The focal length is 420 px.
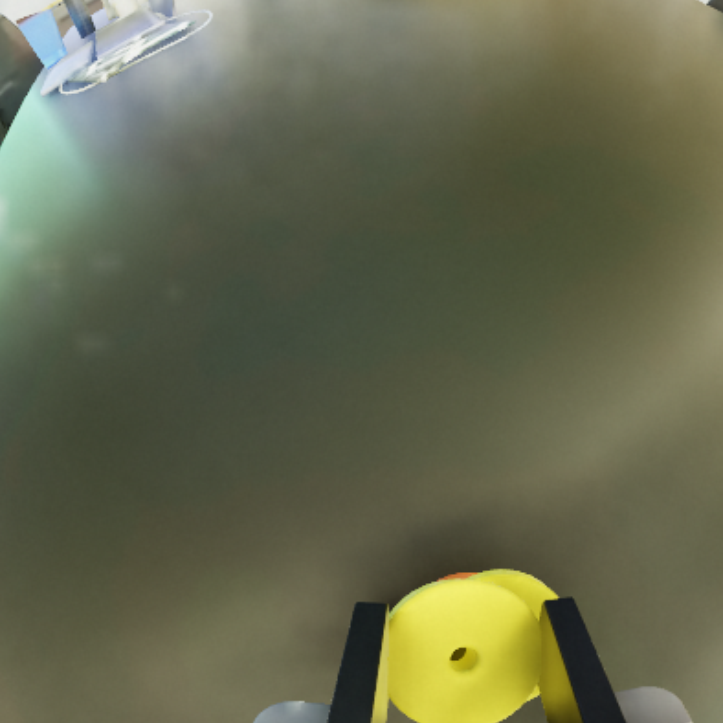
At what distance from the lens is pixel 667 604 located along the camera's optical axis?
9.9 cm

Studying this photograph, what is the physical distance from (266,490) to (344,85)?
270mm

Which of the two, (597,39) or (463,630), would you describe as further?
(597,39)

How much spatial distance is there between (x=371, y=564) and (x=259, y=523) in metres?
0.042

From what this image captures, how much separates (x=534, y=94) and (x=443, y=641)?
30.5cm

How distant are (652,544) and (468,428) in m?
0.080

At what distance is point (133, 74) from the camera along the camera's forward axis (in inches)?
14.67

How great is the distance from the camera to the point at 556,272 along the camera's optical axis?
16.3 centimetres

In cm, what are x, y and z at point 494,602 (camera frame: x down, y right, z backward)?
(5.1, 2.6, -7.5)

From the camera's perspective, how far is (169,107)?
0.294 m

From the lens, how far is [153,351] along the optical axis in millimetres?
178

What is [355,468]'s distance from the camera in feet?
0.464

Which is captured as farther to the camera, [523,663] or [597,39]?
[597,39]

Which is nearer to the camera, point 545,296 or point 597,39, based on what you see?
point 545,296

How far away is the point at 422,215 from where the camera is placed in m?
0.187

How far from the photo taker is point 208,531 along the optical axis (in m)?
0.139

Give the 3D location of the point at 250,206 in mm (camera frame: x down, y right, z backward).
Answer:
(-81, -61, -209)
